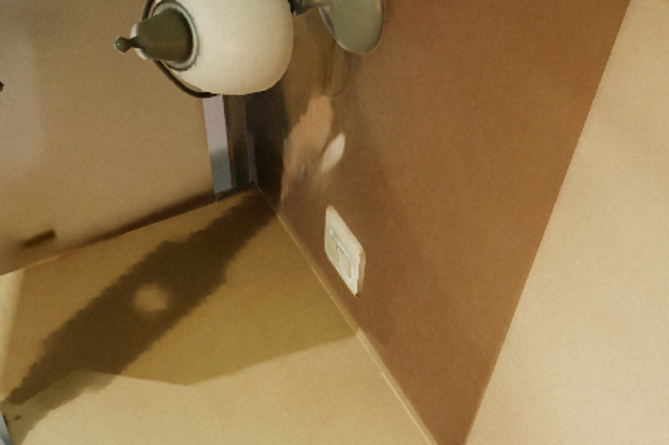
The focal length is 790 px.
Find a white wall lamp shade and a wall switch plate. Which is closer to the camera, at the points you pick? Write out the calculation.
White wall lamp shade: at (260, 41), depth ≈ 62.5 cm
Wall switch plate: at (333, 223), depth ≈ 92.0 cm
Comparison: 62.5 < 92.0
Closer: white wall lamp shade
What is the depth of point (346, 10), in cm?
66.0
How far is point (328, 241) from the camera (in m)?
0.945
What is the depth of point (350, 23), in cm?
66.5
